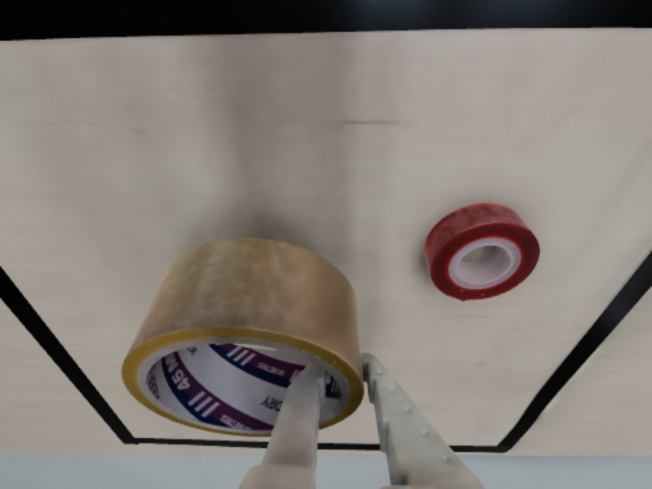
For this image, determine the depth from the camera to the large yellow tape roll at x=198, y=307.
4.5 inches.
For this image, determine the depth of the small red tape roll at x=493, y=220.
6.6 inches.
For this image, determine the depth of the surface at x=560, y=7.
5.0 inches.
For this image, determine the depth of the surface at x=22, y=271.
8.7 inches.
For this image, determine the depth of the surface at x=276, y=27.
5.2 inches.
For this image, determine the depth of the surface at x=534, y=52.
5.4 inches.
